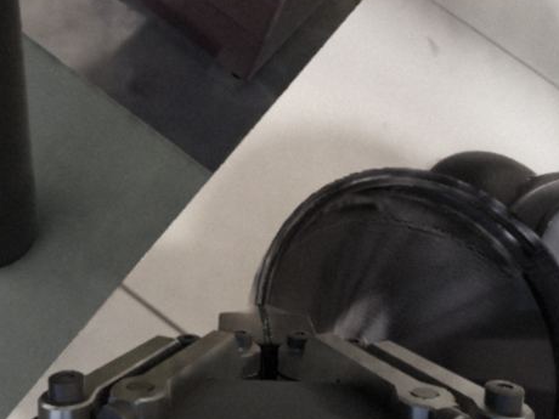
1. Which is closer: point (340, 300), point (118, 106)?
Point (340, 300) sits closer.
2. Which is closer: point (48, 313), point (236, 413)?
Point (236, 413) sits closer.
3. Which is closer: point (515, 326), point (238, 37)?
Point (515, 326) sits closer.
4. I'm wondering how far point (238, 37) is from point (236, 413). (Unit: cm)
It's about 122.4 cm.
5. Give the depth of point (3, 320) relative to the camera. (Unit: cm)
Approximately 84.6 cm.
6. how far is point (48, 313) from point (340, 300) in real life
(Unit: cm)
66.1 cm or so.
